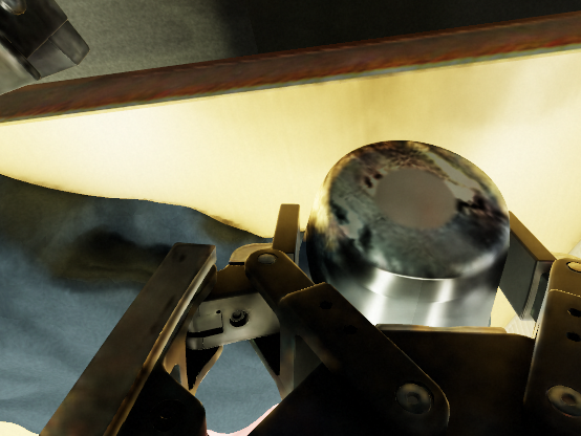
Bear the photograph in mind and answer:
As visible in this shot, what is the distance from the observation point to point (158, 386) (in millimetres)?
79

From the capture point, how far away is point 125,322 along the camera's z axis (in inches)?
3.53

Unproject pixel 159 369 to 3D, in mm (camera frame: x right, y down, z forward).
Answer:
(-23, 28, 83)

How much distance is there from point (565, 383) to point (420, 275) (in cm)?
4.4

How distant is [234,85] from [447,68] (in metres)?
0.094

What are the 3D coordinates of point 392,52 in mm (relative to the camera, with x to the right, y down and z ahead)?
(48, -76, 195)

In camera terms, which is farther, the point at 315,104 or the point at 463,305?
the point at 315,104

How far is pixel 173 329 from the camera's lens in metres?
0.093

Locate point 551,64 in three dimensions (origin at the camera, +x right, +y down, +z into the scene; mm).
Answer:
(112, -66, 175)

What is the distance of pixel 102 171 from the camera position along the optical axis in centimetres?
23.1

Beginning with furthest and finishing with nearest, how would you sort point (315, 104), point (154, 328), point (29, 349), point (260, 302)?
point (29, 349)
point (315, 104)
point (260, 302)
point (154, 328)

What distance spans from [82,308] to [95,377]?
152 mm

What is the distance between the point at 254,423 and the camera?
40.7 centimetres

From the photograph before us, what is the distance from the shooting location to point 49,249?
8.56 inches

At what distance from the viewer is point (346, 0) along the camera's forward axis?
0.854 meters

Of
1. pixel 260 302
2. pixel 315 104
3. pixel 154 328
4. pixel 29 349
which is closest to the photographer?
pixel 154 328

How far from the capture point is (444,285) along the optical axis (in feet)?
0.371

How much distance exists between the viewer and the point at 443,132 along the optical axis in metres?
0.203

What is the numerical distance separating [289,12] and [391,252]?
875 millimetres

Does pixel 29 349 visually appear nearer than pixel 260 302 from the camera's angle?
No

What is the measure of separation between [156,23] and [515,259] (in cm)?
94.5

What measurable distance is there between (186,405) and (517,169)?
0.204 metres
